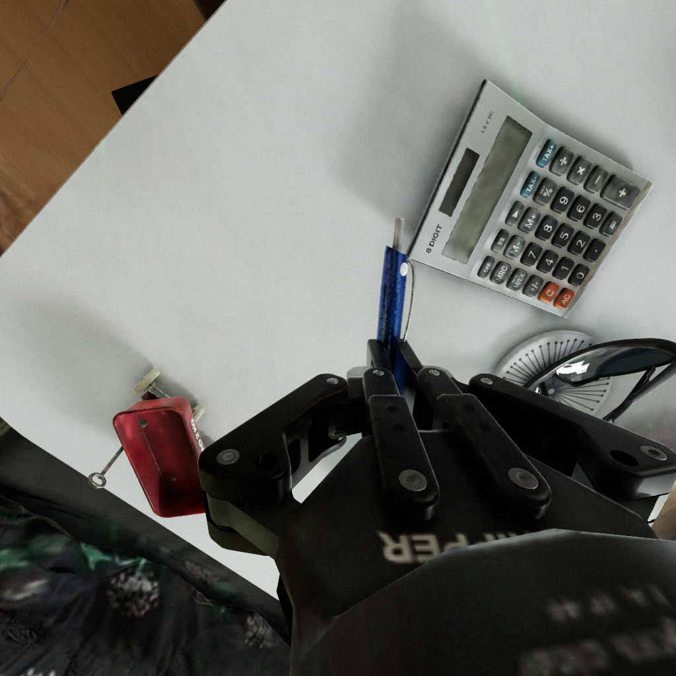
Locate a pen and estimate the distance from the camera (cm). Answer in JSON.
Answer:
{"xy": [391, 269], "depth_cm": 14.4}

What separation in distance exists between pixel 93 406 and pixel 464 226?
307 millimetres

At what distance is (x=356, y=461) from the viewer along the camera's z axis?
86 millimetres

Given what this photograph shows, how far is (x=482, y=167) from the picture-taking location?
7.58 inches

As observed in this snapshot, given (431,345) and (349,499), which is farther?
(431,345)

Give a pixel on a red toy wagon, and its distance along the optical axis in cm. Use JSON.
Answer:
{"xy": [168, 429], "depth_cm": 24.6}

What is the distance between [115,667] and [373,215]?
2.436ft

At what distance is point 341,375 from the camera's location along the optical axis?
26.6cm

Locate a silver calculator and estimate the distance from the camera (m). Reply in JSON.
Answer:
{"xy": [542, 212], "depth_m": 0.213}

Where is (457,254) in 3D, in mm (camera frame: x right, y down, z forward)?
(78, -54, 214)

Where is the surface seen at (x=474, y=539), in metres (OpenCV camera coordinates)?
(0.028, 0.041, 0.066)

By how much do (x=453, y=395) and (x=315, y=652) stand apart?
7.6cm

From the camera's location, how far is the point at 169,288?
0.759 ft

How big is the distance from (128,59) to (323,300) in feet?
3.040

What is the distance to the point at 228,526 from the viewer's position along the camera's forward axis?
0.277 feet

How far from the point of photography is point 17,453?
524 millimetres

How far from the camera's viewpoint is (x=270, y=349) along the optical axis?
0.254 metres

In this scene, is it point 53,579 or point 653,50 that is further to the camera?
point 53,579

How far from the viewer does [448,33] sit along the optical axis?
0.613ft

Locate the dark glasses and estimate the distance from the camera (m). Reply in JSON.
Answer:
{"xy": [565, 371], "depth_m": 0.264}

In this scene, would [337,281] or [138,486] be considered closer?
[337,281]
